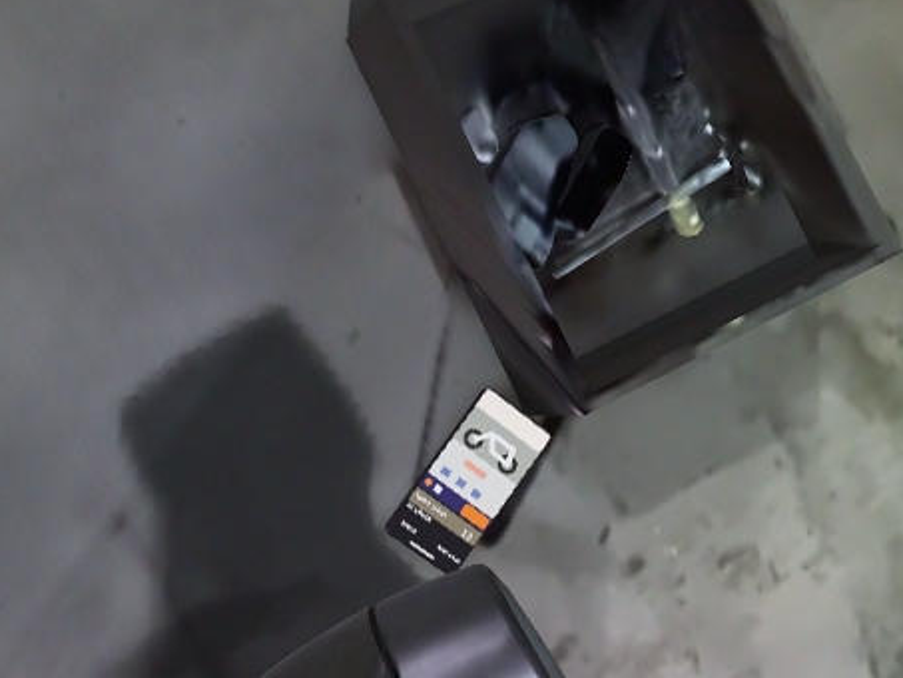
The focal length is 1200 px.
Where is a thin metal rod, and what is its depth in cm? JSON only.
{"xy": [672, 198], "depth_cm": 95.5}
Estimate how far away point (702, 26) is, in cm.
100.7
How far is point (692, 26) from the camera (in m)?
1.011
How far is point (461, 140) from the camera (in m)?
0.864
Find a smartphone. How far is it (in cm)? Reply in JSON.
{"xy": [447, 517], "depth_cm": 91.4}
